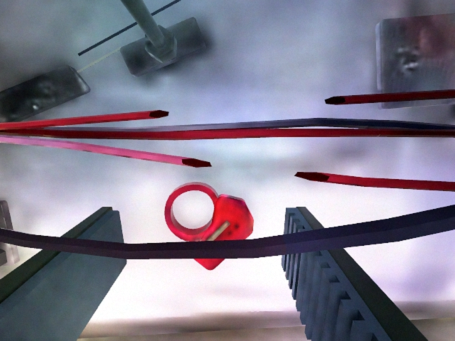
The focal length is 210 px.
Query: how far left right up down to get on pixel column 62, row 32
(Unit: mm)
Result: 69 to the left, 80 up
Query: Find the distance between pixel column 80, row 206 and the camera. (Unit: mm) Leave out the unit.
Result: 112
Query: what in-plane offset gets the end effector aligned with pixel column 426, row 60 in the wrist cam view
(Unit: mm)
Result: 101 to the right, 68 up
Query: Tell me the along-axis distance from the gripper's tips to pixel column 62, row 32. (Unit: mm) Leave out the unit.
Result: 45
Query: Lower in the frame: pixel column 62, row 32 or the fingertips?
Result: the fingertips
